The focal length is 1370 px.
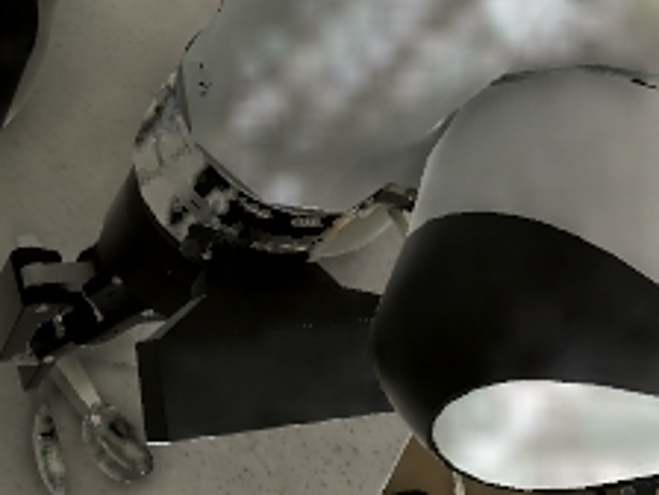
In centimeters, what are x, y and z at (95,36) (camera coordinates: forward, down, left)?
(84.9, -13.0, 14.5)

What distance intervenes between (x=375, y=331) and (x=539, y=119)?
0.08 meters

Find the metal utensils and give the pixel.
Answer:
(125, 458)

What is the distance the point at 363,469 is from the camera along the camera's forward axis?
783 mm

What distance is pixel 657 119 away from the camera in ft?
1.44

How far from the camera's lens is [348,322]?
52.7 centimetres

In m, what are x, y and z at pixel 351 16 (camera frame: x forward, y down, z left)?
(0.416, -0.068, -0.006)

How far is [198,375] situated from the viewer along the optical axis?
1.606 feet

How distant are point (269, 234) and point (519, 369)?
5.40 inches

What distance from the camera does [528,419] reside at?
1.311 ft

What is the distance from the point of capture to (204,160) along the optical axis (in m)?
0.48

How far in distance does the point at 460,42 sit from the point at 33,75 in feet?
1.27

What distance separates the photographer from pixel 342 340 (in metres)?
0.53

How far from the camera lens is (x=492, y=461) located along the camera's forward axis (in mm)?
417
